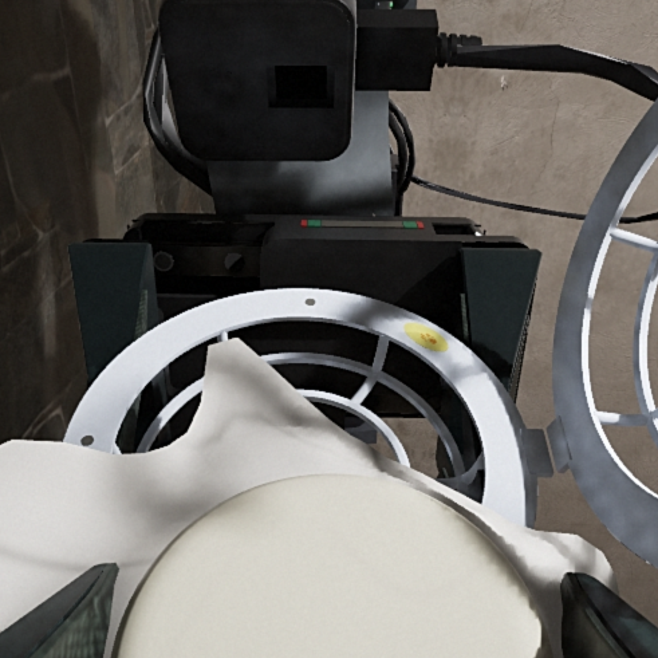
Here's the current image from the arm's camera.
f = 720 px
Q: Is the gap between the camera and point (220, 73) smaller than 30 cm? (yes/no)
A: yes
Q: Guess how far point (396, 530) is from the lens. Answer in centimetres.
A: 9.5 cm
Q: camera to point (639, 199) distance pls
Answer in centimetres.
A: 123.0 cm
Q: Judging by depth only, is point (579, 294) nearer to the viewer than point (603, 355)? (yes/no)
A: yes
Q: Is point (261, 300) or point (605, 645) the nearer one?
A: point (605, 645)
Q: Kindly provide the distance between point (396, 530) and point (579, 294). Answer in centimetres.
A: 6.9 cm
